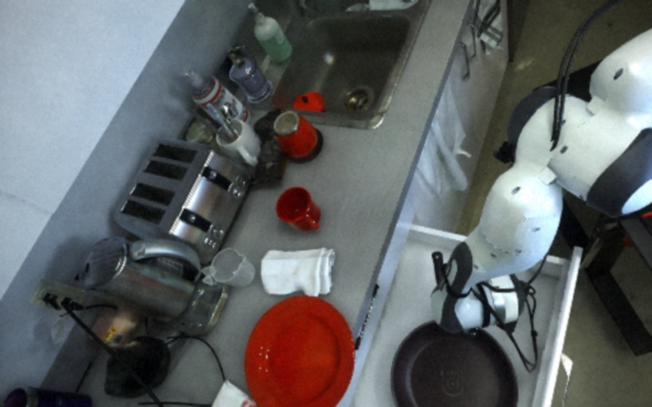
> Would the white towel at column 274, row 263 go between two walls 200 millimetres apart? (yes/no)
yes
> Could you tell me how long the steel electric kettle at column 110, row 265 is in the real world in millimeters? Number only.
255
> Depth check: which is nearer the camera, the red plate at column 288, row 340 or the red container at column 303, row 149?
red plate
